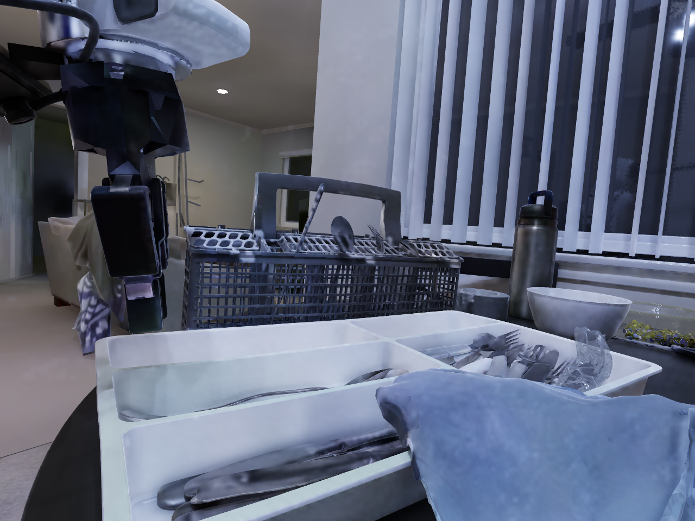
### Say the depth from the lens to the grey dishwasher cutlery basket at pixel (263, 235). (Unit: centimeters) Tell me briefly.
It's roughly 57.9 cm from the lens.

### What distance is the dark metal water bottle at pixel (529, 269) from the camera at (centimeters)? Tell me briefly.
Estimated at 82.2 cm.

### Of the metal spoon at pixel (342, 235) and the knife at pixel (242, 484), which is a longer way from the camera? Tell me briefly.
My answer is the metal spoon.

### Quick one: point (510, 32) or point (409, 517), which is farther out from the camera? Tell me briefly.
I'd go with point (510, 32).

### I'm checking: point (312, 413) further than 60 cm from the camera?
nope

